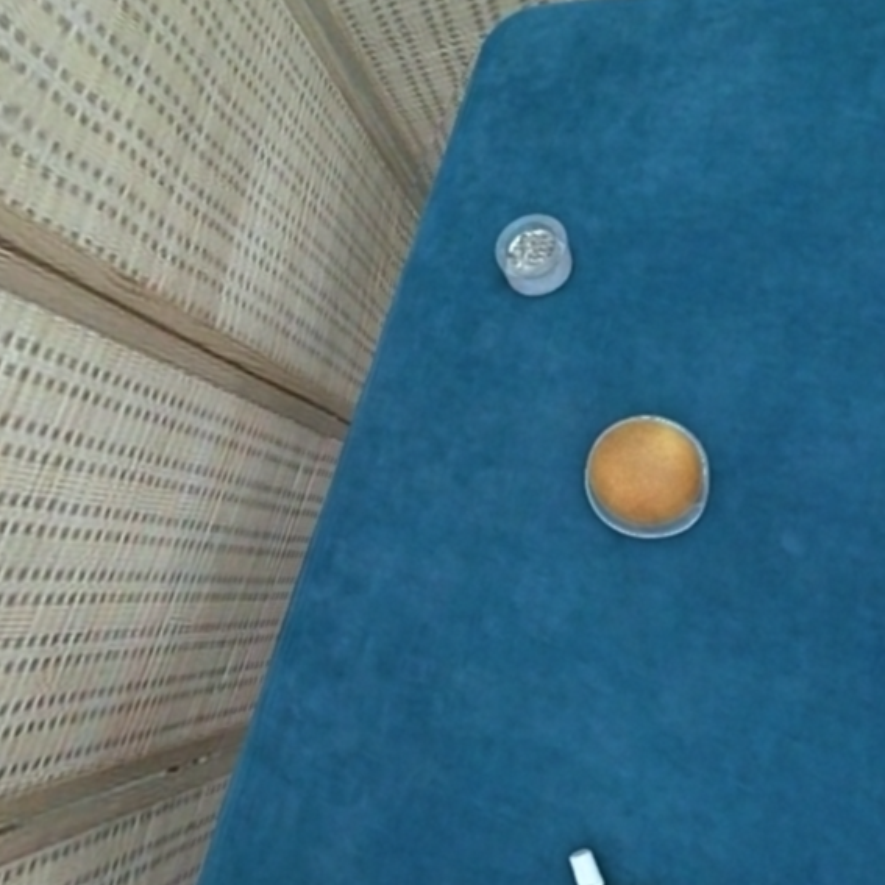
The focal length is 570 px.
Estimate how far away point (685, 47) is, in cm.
52.1
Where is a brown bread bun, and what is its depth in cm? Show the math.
Location: (643, 469)
Opposite edges: (588, 472), (701, 472)
Apparent span = 701 - 588 = 113 px
Physical span ≈ 7.4 cm
Distance from the camera = focal length * physical span / apparent span = 570 * 7.4 / 113 = 37.3 cm
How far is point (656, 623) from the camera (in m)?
0.395
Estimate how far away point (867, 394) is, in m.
0.391
